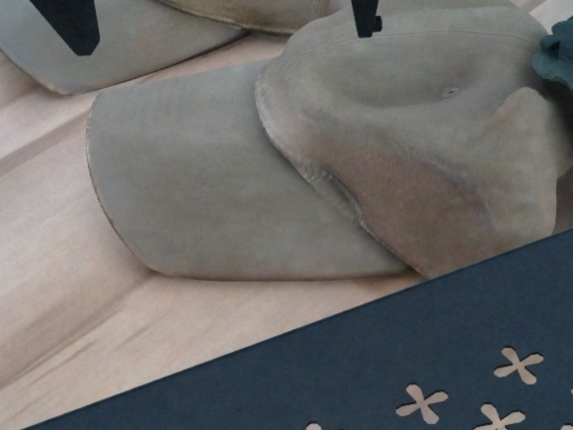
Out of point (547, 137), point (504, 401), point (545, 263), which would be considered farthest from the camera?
point (547, 137)

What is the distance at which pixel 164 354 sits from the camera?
332mm

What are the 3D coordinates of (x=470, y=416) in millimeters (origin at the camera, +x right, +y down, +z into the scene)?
(26, 29, 124)

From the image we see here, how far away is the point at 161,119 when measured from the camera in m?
0.377

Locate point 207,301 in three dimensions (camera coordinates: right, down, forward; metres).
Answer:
(-0.031, 0.035, 0.350)

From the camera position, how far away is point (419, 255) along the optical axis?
334mm

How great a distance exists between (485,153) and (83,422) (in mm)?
204

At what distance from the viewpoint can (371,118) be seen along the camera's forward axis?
1.076 feet

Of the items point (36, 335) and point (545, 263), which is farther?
point (36, 335)

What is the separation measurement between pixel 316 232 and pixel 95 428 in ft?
0.722

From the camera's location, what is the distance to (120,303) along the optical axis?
357mm

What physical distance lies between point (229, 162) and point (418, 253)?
8.6cm

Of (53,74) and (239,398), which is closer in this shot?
(239,398)

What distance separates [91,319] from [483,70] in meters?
0.186

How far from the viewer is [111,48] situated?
1.635ft

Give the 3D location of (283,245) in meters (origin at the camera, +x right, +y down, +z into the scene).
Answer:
(-0.001, 0.012, 0.350)

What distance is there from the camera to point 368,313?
0.142 meters

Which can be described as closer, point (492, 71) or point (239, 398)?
point (239, 398)

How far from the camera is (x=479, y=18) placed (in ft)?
1.203

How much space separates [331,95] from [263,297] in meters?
0.084

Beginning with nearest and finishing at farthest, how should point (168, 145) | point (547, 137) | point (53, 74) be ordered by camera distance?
1. point (547, 137)
2. point (168, 145)
3. point (53, 74)

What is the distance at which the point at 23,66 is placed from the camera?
49.1 centimetres

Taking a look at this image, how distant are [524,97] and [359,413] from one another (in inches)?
8.27
